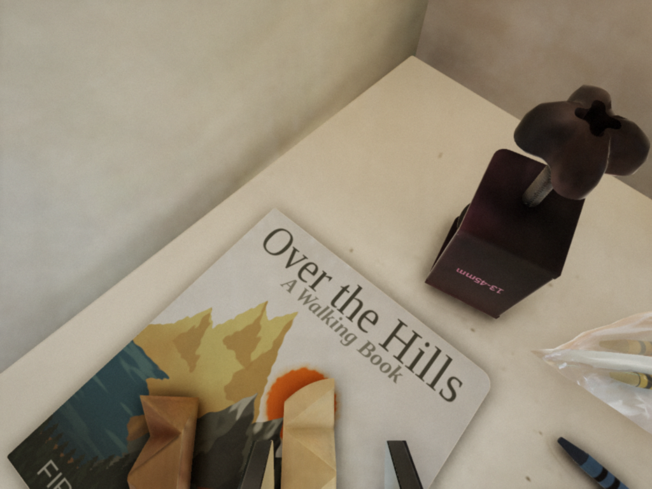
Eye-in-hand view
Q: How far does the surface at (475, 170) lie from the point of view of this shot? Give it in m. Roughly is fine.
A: 0.28 metres
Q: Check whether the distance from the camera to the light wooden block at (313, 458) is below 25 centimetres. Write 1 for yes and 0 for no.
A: 1
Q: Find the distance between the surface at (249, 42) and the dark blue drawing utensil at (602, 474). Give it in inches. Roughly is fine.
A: 11 inches
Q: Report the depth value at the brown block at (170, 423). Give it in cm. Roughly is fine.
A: 17 centimetres
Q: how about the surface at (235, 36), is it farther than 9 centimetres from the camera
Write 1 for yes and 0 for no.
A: 1
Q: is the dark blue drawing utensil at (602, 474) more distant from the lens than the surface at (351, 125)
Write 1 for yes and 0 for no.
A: 0
